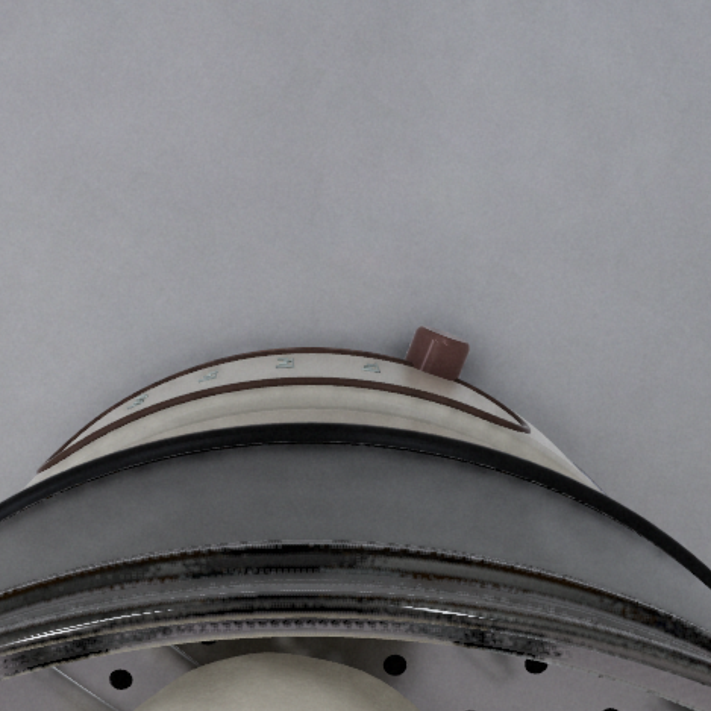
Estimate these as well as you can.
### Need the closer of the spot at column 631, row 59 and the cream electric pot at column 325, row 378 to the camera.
The cream electric pot at column 325, row 378.

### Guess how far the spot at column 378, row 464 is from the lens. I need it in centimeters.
15.8 centimeters.

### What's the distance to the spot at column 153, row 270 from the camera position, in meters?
0.308 meters.

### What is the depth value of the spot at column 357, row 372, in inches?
10.2 inches.

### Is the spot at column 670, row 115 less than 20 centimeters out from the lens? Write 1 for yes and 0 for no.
0

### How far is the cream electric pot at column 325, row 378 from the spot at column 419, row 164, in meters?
0.113 meters.

